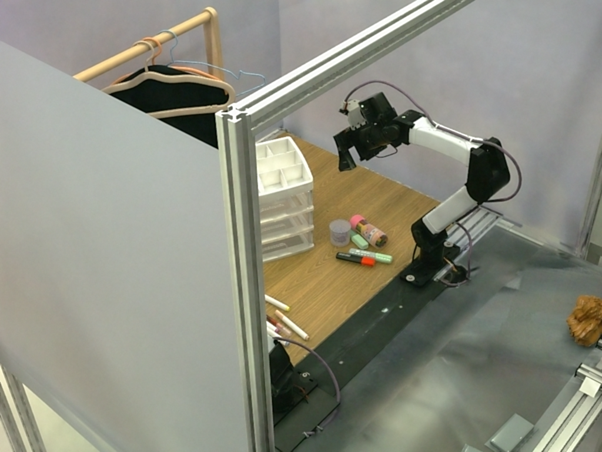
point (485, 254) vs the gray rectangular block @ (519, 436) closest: gray rectangular block @ (519, 436)
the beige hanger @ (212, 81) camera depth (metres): 2.03
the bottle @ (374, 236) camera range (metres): 2.20
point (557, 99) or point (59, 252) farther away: point (557, 99)
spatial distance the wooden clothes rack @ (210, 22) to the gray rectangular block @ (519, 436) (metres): 1.27
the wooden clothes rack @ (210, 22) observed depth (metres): 2.12
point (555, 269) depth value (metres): 2.14
